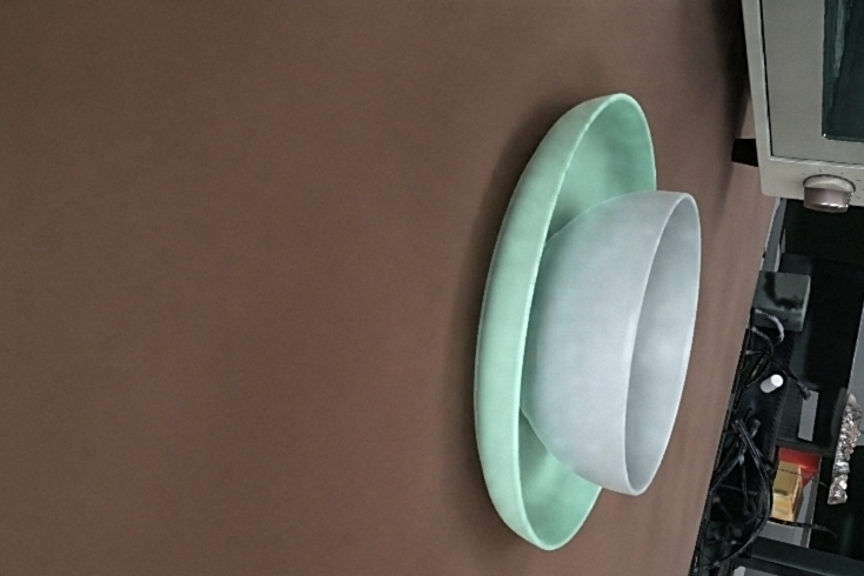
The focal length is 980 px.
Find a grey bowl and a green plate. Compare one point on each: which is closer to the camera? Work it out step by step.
Grey bowl: at (611, 402), depth ~ 33.2 cm
Green plate: at (593, 155), depth ~ 41.3 cm
Comparison: 33.2 < 41.3
Closer: grey bowl
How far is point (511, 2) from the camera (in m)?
0.32
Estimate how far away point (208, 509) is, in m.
0.21
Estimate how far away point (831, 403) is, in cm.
116.2
